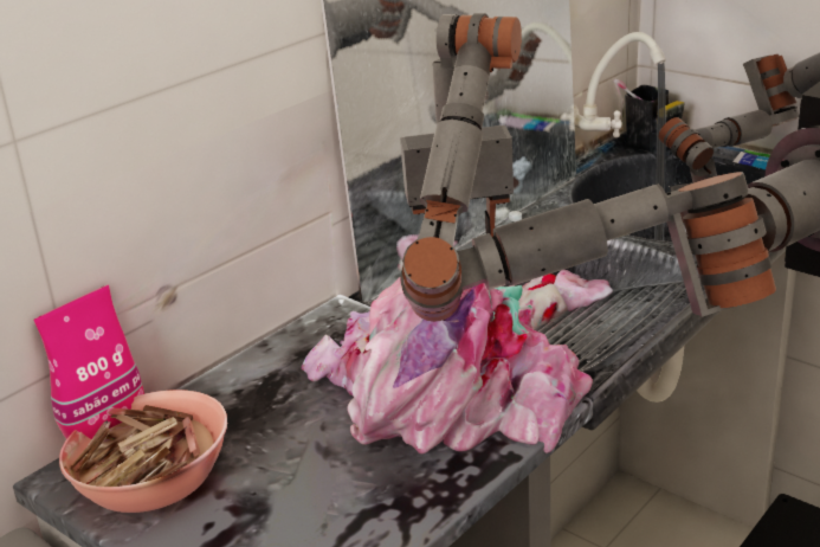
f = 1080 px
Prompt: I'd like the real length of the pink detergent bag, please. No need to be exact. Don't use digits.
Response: seventeen centimetres

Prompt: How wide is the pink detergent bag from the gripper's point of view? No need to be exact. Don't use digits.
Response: eleven centimetres

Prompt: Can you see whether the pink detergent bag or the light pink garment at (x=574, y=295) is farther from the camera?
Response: the light pink garment

